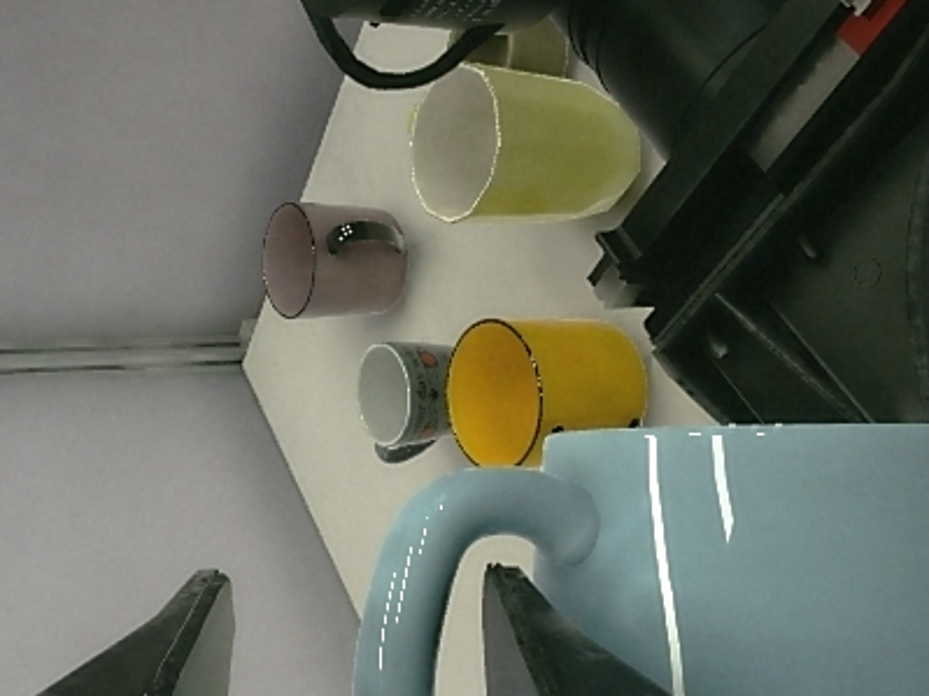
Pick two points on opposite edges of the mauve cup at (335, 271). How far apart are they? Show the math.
Actual size: about 8.4 cm
Edge pixels: (335, 204), (335, 315)
Size in the image = 315 - 204 = 111 px
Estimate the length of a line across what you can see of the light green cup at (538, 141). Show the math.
Actual size: about 12.8 cm
Edge pixels: (410, 141), (637, 141)
Size in the image = 637 - 410 = 227 px
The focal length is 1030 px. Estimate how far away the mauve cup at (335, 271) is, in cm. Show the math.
Distance from the camera = focal length * actual size / size in the image = 1030 * 8.4 / 111 = 77.9 cm
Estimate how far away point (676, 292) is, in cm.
24.4
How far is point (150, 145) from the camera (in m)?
0.916
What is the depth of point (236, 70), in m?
0.894
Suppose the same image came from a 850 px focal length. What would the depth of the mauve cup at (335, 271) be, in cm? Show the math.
Distance from the camera = focal length * actual size / size in the image = 850 * 8.4 / 111 = 64.3 cm
